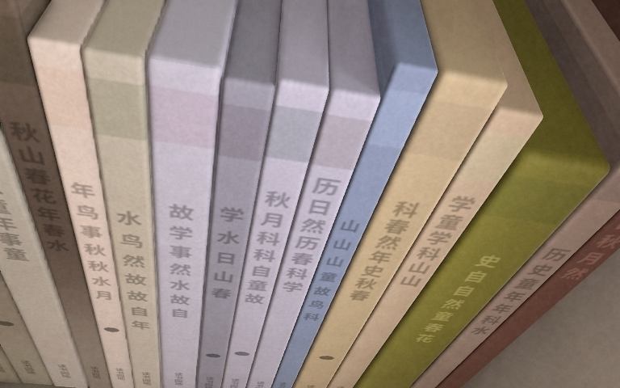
More than 0.09 meters between the camera and the point at (173, 10)? (Y/N)
Y
What's the distance from my viewpoint to the point at (130, 95), in m?
0.126
Give me the range from the camera to the point at (508, 272). I need it in m.
0.185
